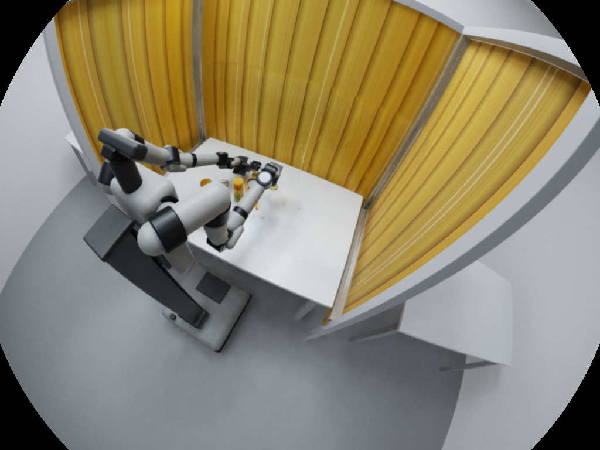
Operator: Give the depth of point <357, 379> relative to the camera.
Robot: 1.3 meters.
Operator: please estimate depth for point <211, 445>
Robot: 0.9 meters.
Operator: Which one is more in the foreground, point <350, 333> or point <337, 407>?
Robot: Point <337, 407>.
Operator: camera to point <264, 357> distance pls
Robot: 1.4 meters.
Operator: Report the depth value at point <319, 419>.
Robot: 1.1 meters.
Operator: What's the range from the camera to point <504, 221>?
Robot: 0.2 meters.
